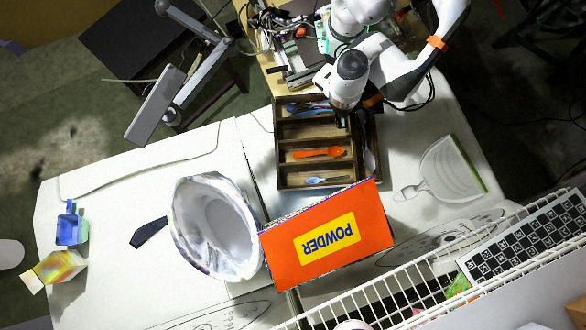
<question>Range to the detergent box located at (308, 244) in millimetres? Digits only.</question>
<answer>842</answer>
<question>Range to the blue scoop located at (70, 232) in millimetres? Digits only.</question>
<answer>1153</answer>
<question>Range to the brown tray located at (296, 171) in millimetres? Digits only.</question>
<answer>1174</answer>
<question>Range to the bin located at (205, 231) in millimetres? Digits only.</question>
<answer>1063</answer>
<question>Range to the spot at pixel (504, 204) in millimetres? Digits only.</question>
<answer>1099</answer>
